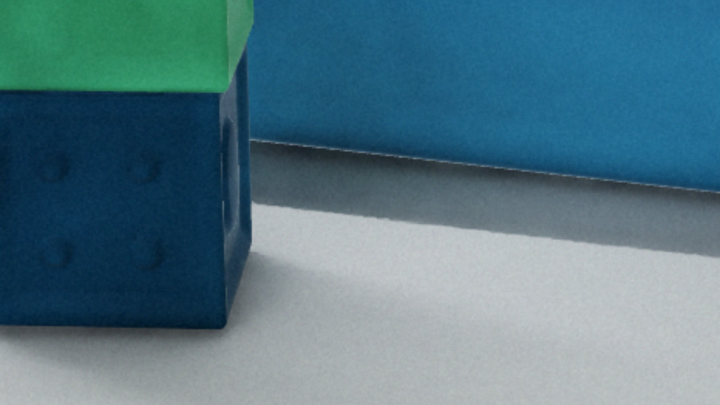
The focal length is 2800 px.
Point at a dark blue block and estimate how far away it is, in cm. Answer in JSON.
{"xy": [93, 223], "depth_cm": 60.7}
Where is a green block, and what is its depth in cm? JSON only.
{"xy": [167, 5], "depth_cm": 59.2}
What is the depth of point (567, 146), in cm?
69.3
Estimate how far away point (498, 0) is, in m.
0.683
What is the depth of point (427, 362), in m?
0.590
